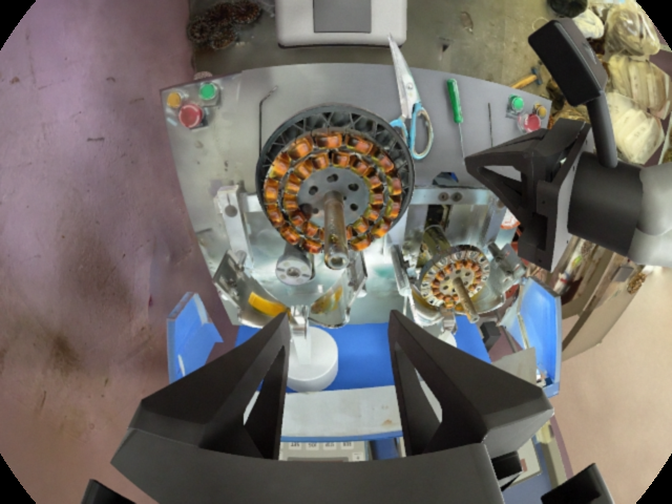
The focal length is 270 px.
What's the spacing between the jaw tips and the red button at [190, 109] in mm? about 388 mm
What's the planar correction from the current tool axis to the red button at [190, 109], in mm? 215 mm to the left and 127 mm up
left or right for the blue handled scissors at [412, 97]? right
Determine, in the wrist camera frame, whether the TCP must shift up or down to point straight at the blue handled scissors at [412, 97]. up
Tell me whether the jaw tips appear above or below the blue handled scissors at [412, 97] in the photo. below
